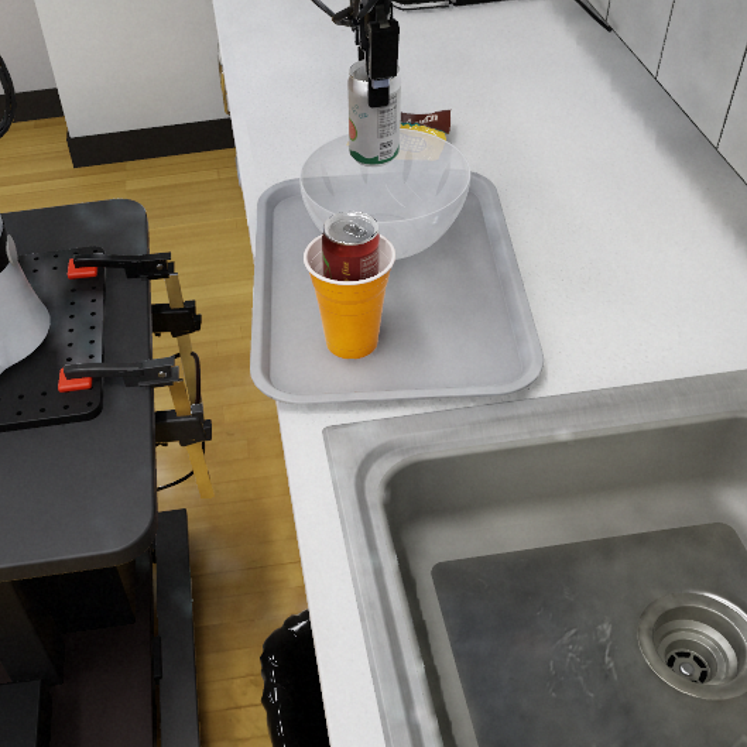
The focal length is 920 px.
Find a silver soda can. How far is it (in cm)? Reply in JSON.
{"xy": [372, 150], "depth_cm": 101.7}
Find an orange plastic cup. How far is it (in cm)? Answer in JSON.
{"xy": [357, 302], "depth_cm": 91.6}
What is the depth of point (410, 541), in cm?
95.1
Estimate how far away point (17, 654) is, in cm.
147.4
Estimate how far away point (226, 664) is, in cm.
168.1
